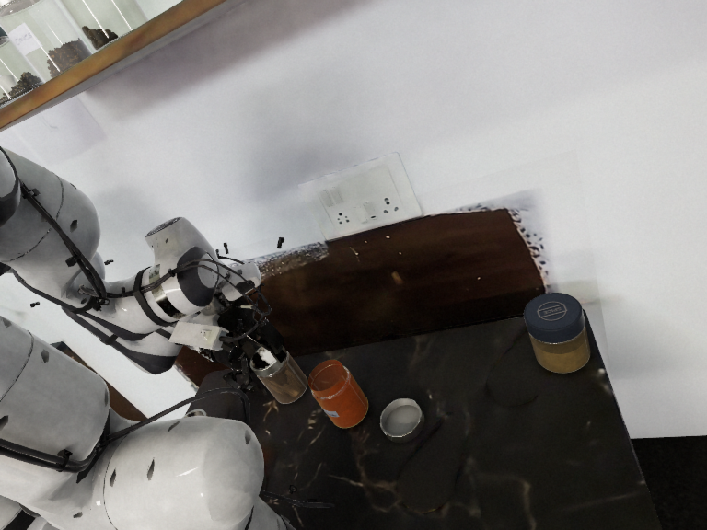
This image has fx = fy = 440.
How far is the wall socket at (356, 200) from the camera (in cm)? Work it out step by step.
Real span: about 23.2 cm
Opposite edges: (313, 215), (410, 182)
Span in pixels = sqrt((410 - 313)^2 + (215 - 182)^2) = 102 px
Depth = focal length * real span / span in pixels = 440 * 23.2 / 102 = 100.1 cm
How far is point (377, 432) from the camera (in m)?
0.795
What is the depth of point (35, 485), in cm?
34.1
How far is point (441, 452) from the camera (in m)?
0.716
